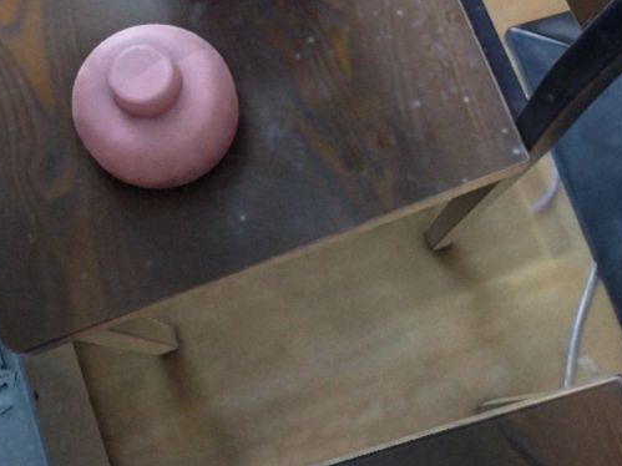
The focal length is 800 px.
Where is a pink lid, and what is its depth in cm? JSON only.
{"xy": [153, 122], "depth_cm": 49.9}
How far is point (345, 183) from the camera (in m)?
0.55
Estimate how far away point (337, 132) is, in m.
0.56
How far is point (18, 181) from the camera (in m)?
0.54
